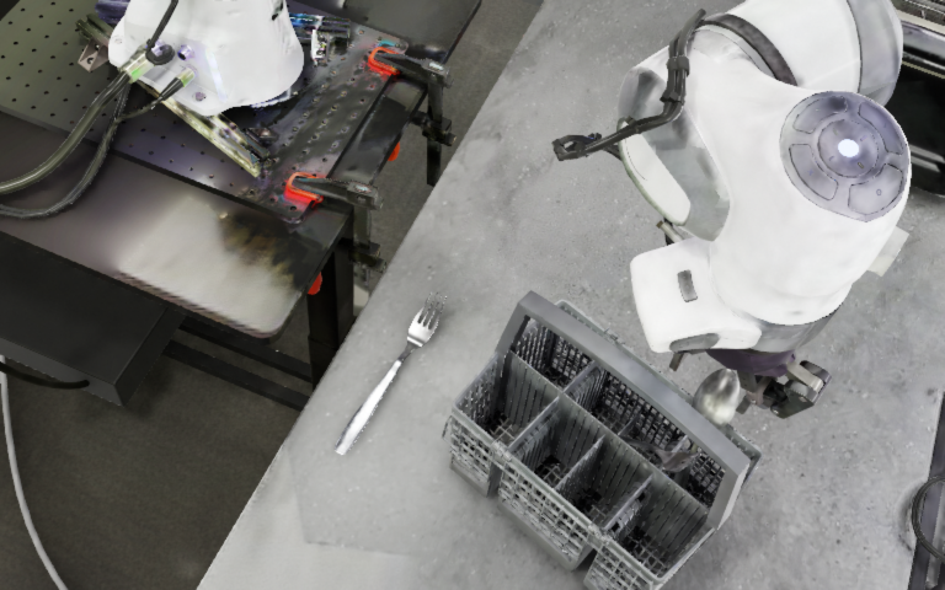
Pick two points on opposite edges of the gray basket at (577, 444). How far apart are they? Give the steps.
True size ≈ 22.7 cm
Edges: (484, 365), (704, 542)
Size in the image = sqrt((704 - 484)^2 + (542 - 365)^2) = 282 px
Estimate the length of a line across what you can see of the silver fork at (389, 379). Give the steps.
True size ≈ 17.9 cm
Edges: (342, 454), (440, 299)
Size in the image = sqrt((440 - 342)^2 + (454 - 299)^2) = 183 px
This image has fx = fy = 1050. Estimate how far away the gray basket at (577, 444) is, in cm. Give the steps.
Distance = focal length * true size / size in the image = 1050 * 22.7 / 282 = 84.5 cm
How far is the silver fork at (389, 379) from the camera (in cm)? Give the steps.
Distance = focal length * true size / size in the image = 1050 * 17.9 / 183 = 102.7 cm
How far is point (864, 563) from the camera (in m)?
0.937
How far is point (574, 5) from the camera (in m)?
1.301
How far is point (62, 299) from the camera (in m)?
1.856
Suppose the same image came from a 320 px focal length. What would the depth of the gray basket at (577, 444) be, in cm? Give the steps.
Distance = focal length * true size / size in the image = 320 * 22.7 / 282 = 25.8 cm
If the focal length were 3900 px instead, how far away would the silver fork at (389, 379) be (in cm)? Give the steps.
Distance = focal length * true size / size in the image = 3900 * 17.9 / 183 = 381.5 cm
